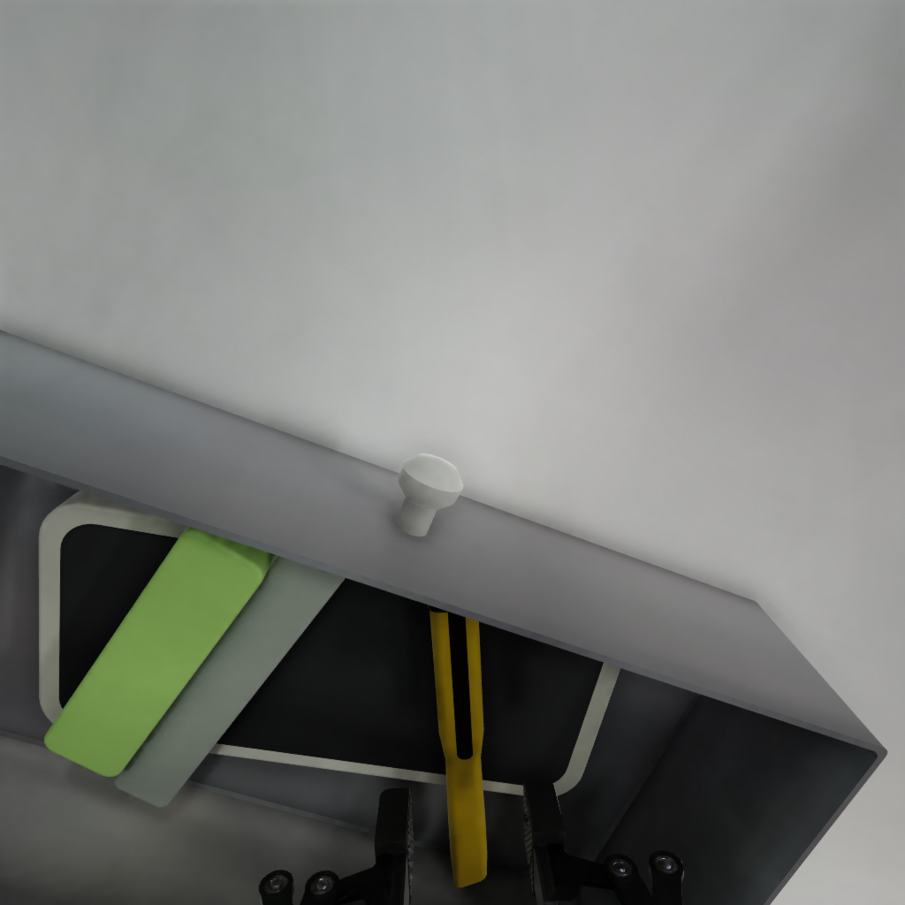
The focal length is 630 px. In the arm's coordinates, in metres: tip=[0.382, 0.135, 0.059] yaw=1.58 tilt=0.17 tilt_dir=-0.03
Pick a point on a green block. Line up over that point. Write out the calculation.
Green block: pixel (150, 698)
Spot straight below the gripper: (465, 763)
Error right in the picture ≈ -0.081 m
Error up in the picture ≈ 0.035 m
Picture right, in the arm's axes = (cos(yaw), sin(yaw)) = (cos(1.58), sin(1.58)) = (-0.009, 1.000)
Picture up, in the arm's axes = (-sin(yaw), cos(yaw)) = (-1.000, -0.009)
Move = error right * picture right + error up * picture up = -0.081 * (-0.009, 1.000) + 0.035 * (-1.000, -0.009) = (-0.034, -0.081) m
Target = tip + move = (0.382, 0.135) + (-0.034, -0.081) = (0.348, 0.054) m
Distance to move = sqrt((-0.034)^2 + (-0.081)^2) = 0.088 m
Lined up before the move (within 0.02 m)? 0.088 >= 0.02, so no
